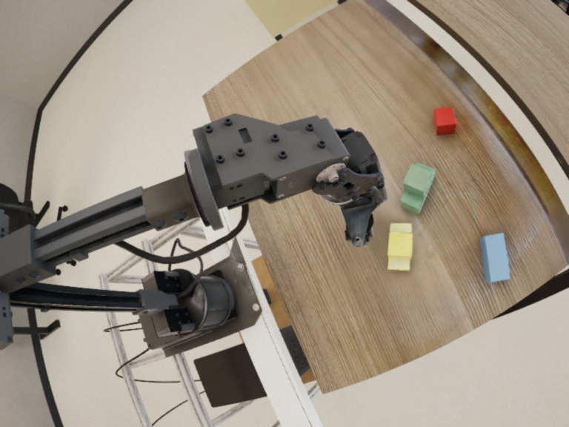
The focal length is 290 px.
Operator: What is the distance between the camera and the blue block at (492, 245)? Use cm.
Robot: 29.9 cm
Operator: For this image, is the camera closer to the red cube at (442, 127) or not, when compared with point (196, 400)? (Y/N)
Robot: Y
Operator: nearer the camera? the green block at (422, 176) or point (375, 133)
Robot: the green block at (422, 176)
